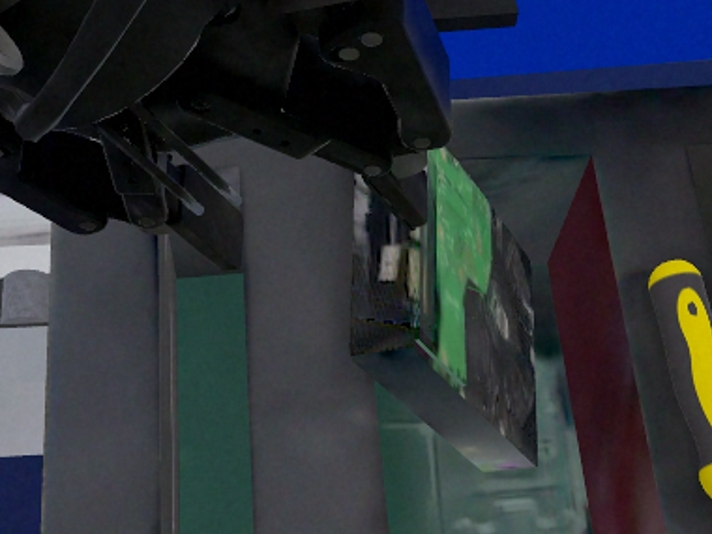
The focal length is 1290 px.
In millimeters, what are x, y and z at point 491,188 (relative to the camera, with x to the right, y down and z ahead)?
(58, -34, 551)

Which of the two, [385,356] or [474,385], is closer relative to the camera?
[385,356]

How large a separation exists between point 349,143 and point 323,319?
0.482ft

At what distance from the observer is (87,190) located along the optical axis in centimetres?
39.2

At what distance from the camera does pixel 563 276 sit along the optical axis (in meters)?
0.590

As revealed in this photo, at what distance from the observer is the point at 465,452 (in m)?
0.544

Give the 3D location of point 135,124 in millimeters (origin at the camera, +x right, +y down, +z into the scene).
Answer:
(-57, -37, 338)

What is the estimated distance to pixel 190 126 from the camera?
35.0 centimetres

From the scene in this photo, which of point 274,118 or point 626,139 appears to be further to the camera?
point 626,139

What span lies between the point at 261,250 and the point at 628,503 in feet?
0.571

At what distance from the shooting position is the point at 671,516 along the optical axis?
463 millimetres

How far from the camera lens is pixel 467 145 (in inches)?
20.93

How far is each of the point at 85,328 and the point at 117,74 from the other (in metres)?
0.213

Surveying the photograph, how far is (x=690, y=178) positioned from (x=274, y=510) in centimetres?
21.8

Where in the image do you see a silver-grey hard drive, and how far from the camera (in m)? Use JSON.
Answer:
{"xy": [426, 295], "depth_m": 0.460}

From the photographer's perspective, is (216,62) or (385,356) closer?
(216,62)

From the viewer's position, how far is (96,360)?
18.90 inches

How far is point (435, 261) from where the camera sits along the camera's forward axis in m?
0.475
